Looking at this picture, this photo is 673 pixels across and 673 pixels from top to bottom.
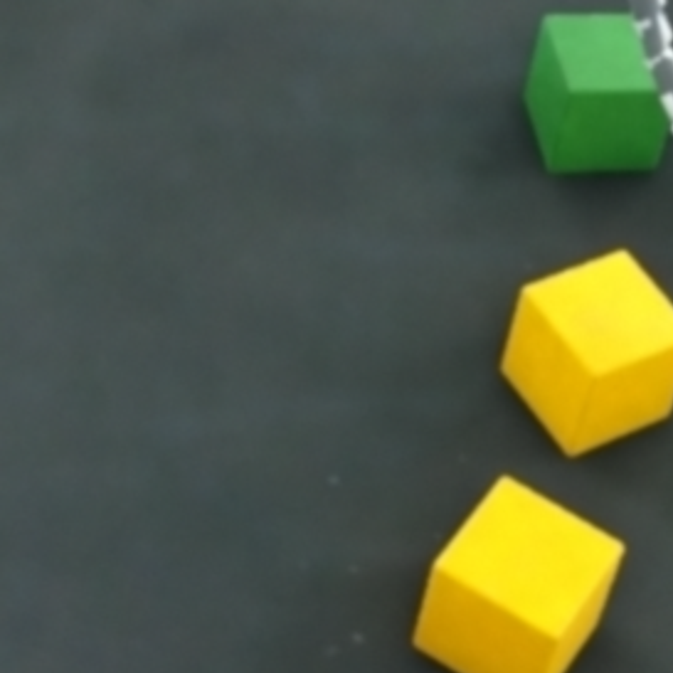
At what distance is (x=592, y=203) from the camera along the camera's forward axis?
58.5 cm

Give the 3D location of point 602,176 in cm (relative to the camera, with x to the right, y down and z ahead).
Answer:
(7.0, -4.2, 59.3)

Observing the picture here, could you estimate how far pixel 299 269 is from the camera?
0.557 metres

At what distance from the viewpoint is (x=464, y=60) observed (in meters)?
0.616

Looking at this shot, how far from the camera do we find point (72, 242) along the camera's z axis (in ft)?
1.816

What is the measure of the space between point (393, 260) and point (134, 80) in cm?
8.9

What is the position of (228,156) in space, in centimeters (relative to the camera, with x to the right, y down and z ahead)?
(-2.8, -4.7, 58.0)

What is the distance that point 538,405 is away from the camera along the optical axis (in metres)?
0.532

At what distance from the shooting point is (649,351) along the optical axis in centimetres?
51.3

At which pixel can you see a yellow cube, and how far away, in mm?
(521, 612), 461 mm

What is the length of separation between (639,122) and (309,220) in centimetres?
9.0

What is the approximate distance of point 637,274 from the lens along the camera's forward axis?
0.528 m

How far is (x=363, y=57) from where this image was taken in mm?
612
